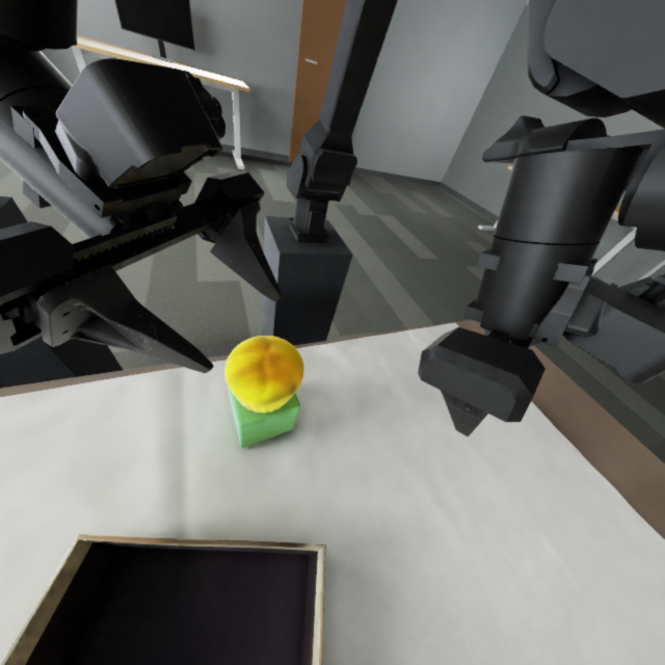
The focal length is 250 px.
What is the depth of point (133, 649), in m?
0.17
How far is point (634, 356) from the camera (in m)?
0.14
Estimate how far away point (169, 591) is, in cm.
18.6
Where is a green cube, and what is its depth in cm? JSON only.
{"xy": [278, 420], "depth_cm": 25.2}
